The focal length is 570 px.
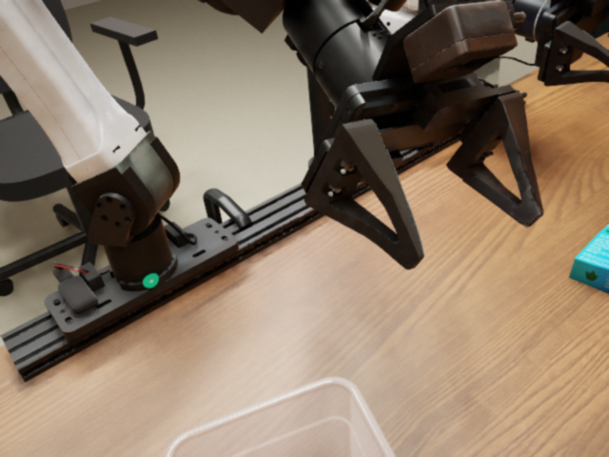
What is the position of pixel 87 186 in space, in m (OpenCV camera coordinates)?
(-0.192, -0.037, 0.498)

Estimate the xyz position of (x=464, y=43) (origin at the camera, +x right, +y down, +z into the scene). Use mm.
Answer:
(76, -87, 267)

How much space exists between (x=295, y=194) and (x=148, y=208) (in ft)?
0.833

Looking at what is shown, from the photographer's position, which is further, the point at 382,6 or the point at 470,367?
the point at 470,367

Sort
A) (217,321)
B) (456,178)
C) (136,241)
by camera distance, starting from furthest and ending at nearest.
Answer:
(456,178) → (217,321) → (136,241)

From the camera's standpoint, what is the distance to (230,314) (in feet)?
1.925

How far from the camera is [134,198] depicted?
495mm

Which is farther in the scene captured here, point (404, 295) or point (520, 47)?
point (520, 47)

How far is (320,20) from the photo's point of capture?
37.0 centimetres

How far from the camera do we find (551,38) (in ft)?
1.990

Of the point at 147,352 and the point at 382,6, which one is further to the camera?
the point at 147,352

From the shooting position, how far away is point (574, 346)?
51.2 centimetres

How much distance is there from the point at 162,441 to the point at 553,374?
33.9 cm

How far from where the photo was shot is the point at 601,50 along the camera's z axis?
0.563m

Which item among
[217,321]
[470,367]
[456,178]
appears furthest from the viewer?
[456,178]

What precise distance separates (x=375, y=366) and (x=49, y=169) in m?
1.194

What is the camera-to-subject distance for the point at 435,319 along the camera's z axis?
55.4cm

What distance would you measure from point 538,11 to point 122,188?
48.9cm

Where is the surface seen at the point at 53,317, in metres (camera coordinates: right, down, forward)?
(-0.245, 0.087, 0.553)

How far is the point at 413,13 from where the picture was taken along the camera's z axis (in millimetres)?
788

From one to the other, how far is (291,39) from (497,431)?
34.3 centimetres

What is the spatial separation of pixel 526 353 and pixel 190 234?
1.205 feet

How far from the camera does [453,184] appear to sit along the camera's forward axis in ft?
2.431
